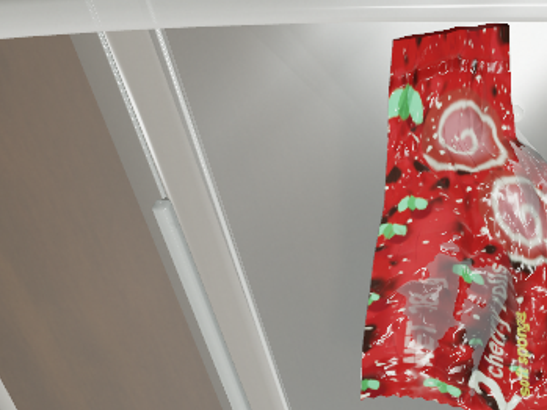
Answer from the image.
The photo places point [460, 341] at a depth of 33 cm.
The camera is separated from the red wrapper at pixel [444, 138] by 28 cm.
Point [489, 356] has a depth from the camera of 33 cm.
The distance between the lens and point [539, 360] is 32 cm.
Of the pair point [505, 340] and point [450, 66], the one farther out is point [505, 340].
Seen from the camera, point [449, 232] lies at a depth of 30 cm.
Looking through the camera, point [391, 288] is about 32 cm away.
